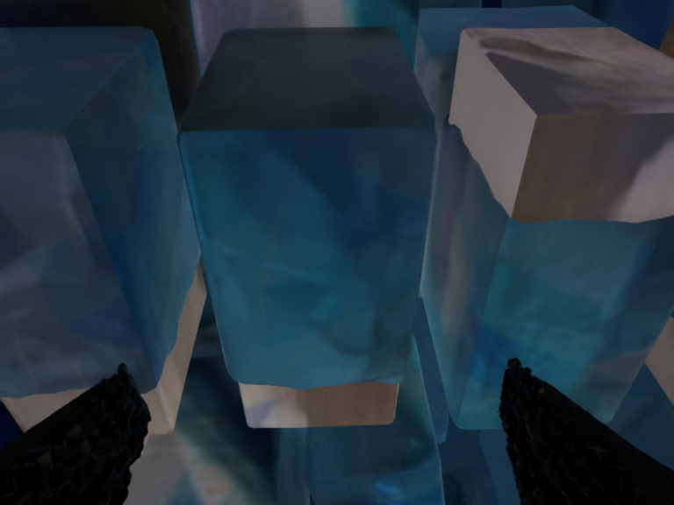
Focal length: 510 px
Report the depth value at the spot at pixel (545,148).
=> 13 cm
From where the camera stands, is the blue tissue packet at (337,295) or the spot at pixel (320,469) closer?
=> the blue tissue packet at (337,295)
From this vantage point, how far off is the spot at pixel (507,276)?
=> 16 cm
